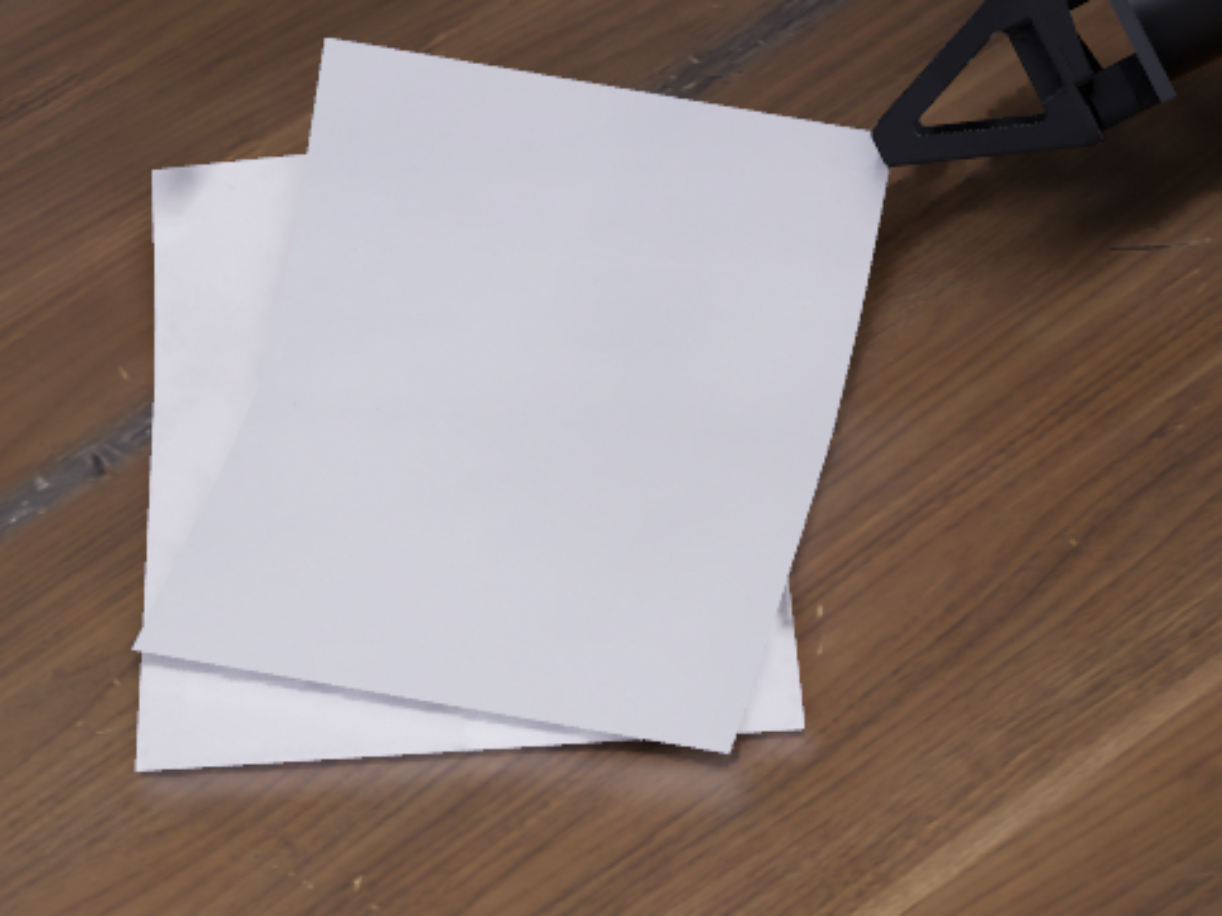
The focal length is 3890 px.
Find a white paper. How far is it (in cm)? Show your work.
Position in the image: (648, 315)
Edge pixels: (268, 349), (827, 448)
Apparent span = √((827 − 268)² + (448 − 349)²) = 568 px
Physical span ≈ 21.3 cm
Distance from the camera = focal length × physical span ÷ apparent span = 3890 × 21.3 ÷ 568 = 145.9 cm
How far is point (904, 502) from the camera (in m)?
1.396
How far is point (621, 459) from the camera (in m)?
1.419
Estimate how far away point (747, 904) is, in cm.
128.0
